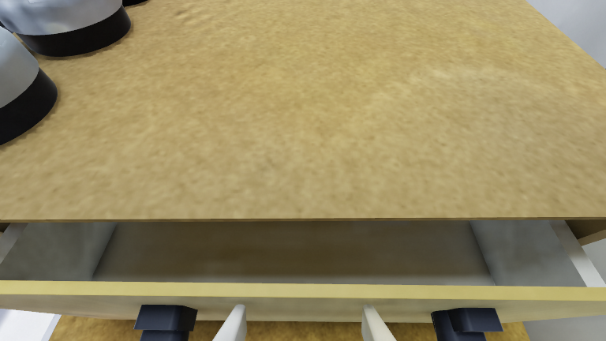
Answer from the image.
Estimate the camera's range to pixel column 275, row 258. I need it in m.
0.223 m
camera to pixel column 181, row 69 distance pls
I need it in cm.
16.1 cm
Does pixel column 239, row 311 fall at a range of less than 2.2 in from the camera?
No
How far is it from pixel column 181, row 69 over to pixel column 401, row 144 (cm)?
14.6 cm
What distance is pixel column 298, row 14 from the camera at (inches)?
8.2 in
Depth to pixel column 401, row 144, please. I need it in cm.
12.6 cm
